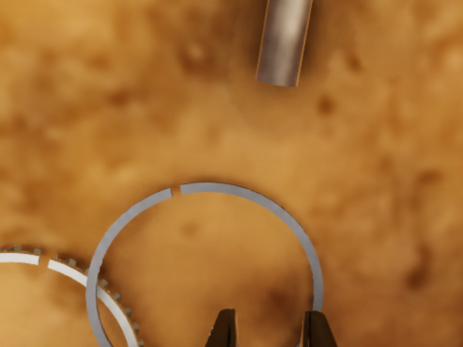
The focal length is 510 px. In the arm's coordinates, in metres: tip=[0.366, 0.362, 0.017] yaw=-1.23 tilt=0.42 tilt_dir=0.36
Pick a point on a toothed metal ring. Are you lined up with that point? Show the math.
Toothed metal ring: pixel (140, 340)
Spot straight below the gripper: (268, 307)
Offset right in the picture ≈ -0.030 m
Offset up in the picture ≈ -0.009 m
Picture right, in the arm's axes = (cos(yaw), sin(yaw)) = (cos(-1.23), sin(-1.23)) = (0.334, -0.942)
Picture up, in the arm's axes = (-sin(yaw), cos(yaw)) = (0.942, 0.334)
Move = offset right × picture right + offset up × picture up = -0.030 × (0.334, -0.942) + (-0.009) × (0.942, 0.334) = (-0.018, 0.025) m
New position = tip + move = (0.366, 0.362) + (-0.018, 0.025) = (0.348, 0.387) m
Length of the move = √((-0.018)² + 0.025²) = 0.031 m
Lined up (within 0.02 m)? 0.031 ≥ 0.02, so no
